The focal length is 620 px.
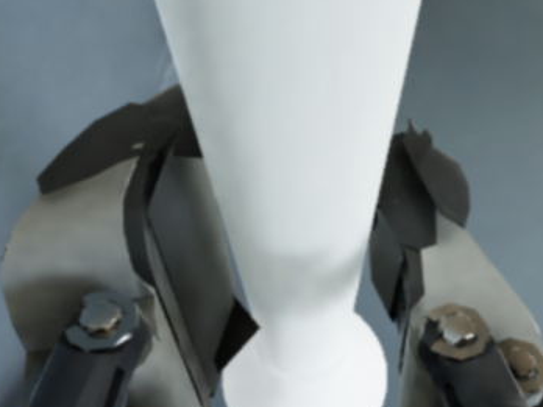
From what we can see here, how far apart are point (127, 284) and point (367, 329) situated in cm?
17.6

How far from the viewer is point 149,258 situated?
84 mm

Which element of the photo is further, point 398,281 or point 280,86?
point 398,281

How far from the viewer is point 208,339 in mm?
118

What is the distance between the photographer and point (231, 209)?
3.57 inches

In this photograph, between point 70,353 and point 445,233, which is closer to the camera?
point 70,353

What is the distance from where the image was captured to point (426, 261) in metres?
0.099

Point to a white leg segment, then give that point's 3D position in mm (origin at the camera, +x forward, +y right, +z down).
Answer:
[303, 94], at (60, 3, -10)

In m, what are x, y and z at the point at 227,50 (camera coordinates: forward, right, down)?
(0.056, -0.004, -0.013)

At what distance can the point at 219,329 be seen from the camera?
12.3cm

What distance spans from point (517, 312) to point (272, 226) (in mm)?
40

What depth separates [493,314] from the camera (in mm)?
92

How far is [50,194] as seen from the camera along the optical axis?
0.087 m

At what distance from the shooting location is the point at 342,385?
208 mm

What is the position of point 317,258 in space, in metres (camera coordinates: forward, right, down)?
(0.098, 0.007, 0.009)

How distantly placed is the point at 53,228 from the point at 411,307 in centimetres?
5.2

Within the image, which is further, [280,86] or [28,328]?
[28,328]

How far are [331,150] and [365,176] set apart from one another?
1.3cm
